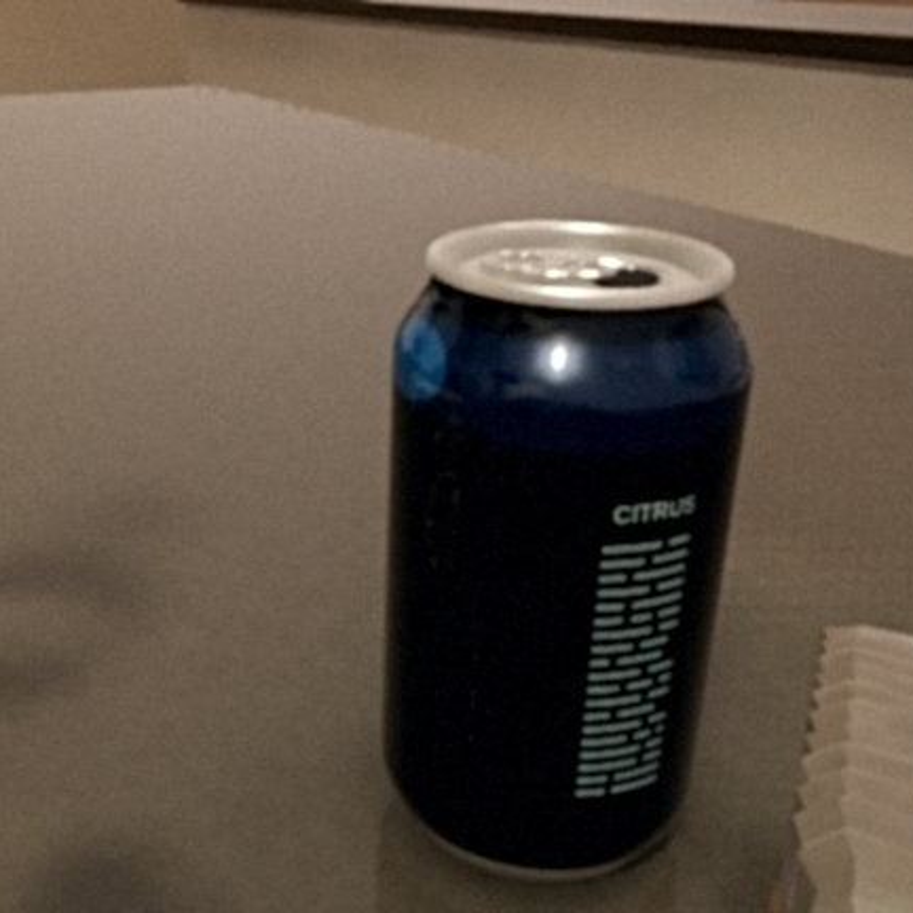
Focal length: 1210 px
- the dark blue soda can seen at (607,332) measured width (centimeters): 6
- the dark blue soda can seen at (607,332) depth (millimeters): 199
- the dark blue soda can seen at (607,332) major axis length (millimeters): 130
